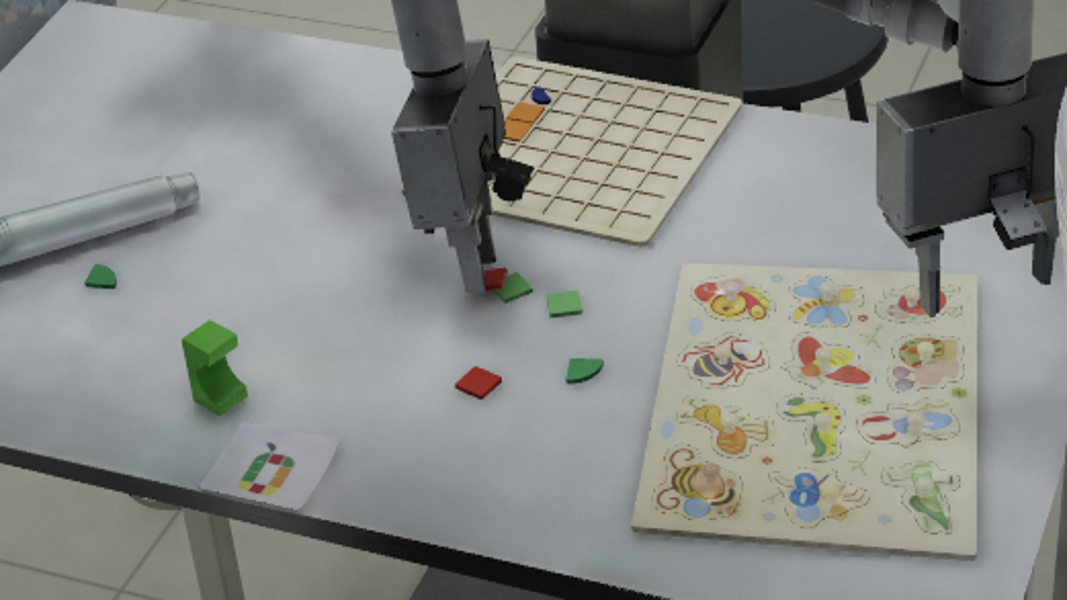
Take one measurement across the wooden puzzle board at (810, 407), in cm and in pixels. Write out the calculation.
Actual span ≈ 23.1 cm
Edges: (655, 398), (976, 418)
Span in pixels = √((976 - 655)² + (418 - 398)²) = 322 px
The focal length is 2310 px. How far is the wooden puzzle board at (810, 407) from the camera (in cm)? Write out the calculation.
Distance = focal length · actual span / span in pixels = 2310 · 23.1 / 322 = 165.7 cm
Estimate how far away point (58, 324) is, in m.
1.820
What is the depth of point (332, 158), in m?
1.983
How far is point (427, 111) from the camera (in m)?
1.697
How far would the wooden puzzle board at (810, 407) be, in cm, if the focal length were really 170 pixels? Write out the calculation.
Distance = focal length · actual span / span in pixels = 170 · 23.1 / 322 = 12.2 cm
